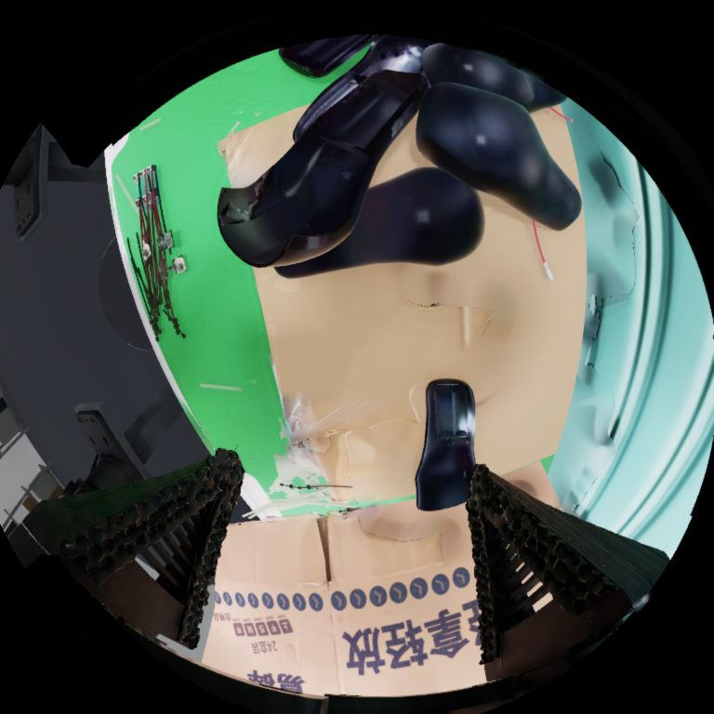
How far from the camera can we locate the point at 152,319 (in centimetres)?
18.7

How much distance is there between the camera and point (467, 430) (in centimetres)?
23.2

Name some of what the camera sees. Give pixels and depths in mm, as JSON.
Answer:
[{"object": "translucent strips", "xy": [289, 502], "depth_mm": 291}, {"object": "wired terminal sets", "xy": [147, 192], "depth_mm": 140}, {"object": "empty housing", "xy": [301, 200], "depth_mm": 144}, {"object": "wired black housing", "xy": [472, 136], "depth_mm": 89}]

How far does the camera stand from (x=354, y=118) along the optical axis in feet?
0.380

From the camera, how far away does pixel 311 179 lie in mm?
138

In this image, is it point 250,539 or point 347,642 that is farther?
point 250,539

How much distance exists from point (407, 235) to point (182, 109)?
21.3cm

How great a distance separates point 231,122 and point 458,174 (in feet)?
0.546

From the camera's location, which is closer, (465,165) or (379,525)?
(465,165)

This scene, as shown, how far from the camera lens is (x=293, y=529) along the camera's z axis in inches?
11.59

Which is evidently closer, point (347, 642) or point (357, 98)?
point (357, 98)

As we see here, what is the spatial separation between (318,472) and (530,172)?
31.2 centimetres

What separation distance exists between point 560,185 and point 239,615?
1.731 ft

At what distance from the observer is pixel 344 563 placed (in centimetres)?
24.7

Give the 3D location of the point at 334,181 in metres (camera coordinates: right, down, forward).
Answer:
(-0.013, -0.102, 0.135)

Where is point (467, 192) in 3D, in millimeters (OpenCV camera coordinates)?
(64, -96, 130)

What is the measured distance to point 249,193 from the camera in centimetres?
12.9

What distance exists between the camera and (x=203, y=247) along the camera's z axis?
0.567 feet
